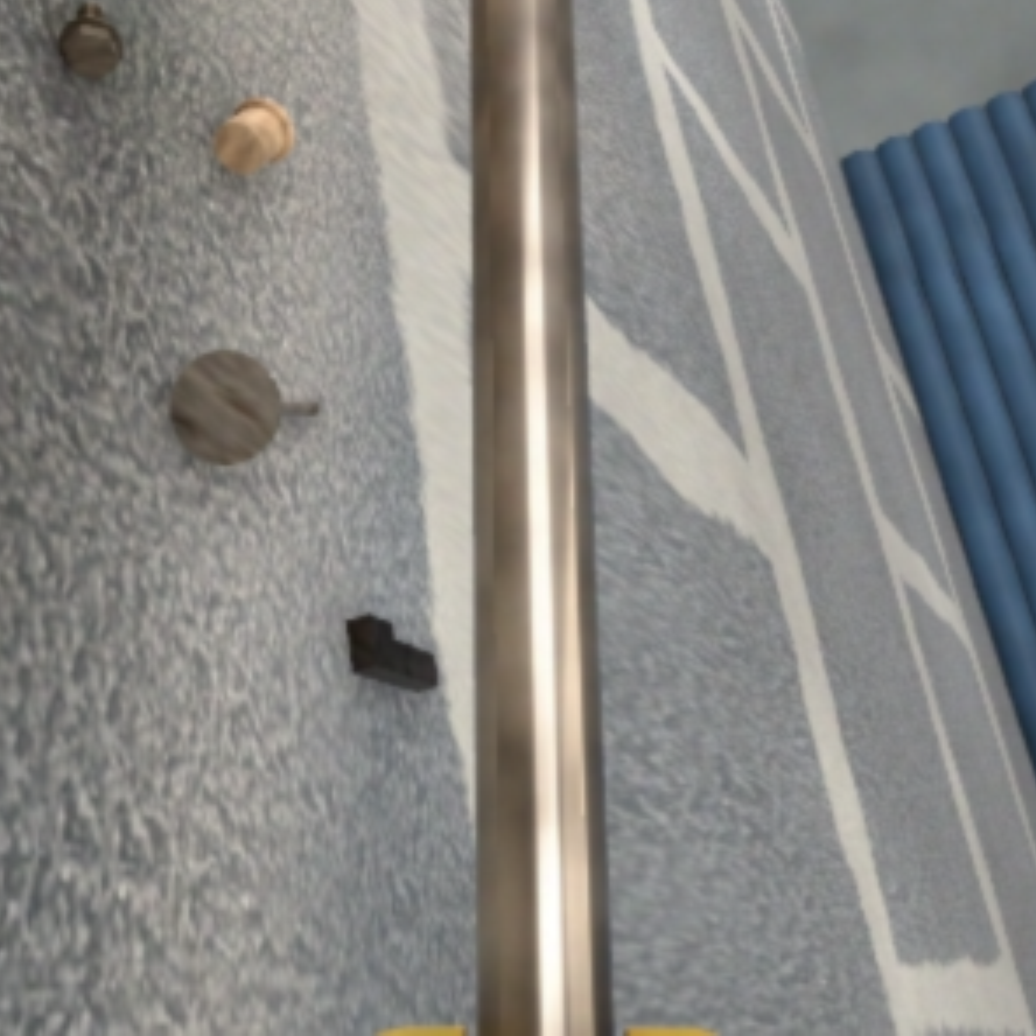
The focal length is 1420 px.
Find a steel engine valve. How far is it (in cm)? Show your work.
Pixel: (222, 414)
Edges: (181, 374), (271, 440)
Span in the image = sqrt((271 - 181)^2 + (440 - 374)^2) = 112 px
Actual span: about 3.4 cm
Depth = focal length * actual span / span in the image = 1420 * 3.4 / 112 = 43.1 cm
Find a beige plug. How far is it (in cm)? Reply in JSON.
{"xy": [253, 141], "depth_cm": 49.4}
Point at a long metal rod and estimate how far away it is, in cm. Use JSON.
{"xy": [547, 593], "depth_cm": 9.6}
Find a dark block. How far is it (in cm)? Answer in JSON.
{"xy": [365, 659], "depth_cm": 46.6}
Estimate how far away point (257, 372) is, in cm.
41.5
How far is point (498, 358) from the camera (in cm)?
10.3
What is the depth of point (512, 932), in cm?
8.8
